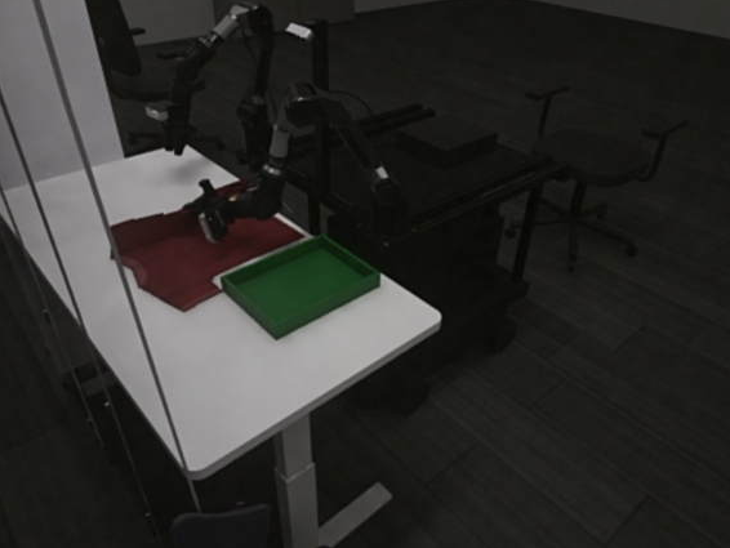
Pick the farther one: the chair located at (232, 534) or the box located at (299, 272). Tell me briefly. Answer: I'd go with the box.
Measure how much further back the spot at pixel (587, 409) is relative to the spot at pixel (164, 347). Tell me briefly. Answer: By about 2.8 ft.
Looking at this photo, what's the depth of the spot at pixel (552, 321)? Tell me briefly. Answer: Around 7.7 ft.
Taking 3 ft as the threshold, is the spot at pixel (321, 324) beyond it from the camera? Write 1 for yes and 0 for no. Answer: 1
What's the camera depth reading for the spot at pixel (27, 371)? Tell me briefly. Answer: Roughly 6.8 ft.
5.5 ft: is the spot at pixel (277, 261) farther than that from the camera? Write 1 for yes and 0 for no. Answer: 0
How far do you reckon the chair located at (232, 534) is from the box located at (299, 272)? Tell me briefly. Answer: Looks like 1.9 ft.
